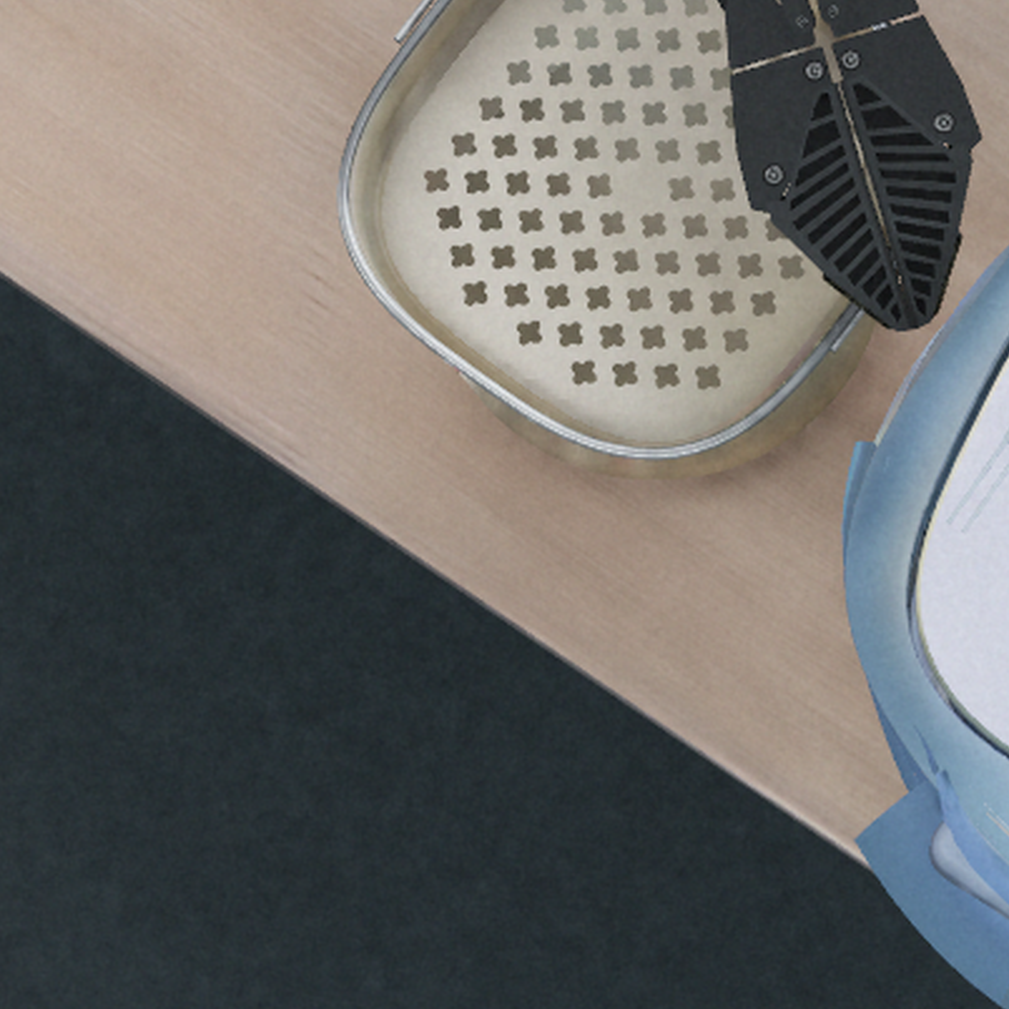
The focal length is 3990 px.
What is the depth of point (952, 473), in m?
0.92
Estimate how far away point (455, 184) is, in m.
1.10
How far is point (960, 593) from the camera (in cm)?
91.3
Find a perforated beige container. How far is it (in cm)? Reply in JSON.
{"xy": [455, 46], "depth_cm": 110.8}
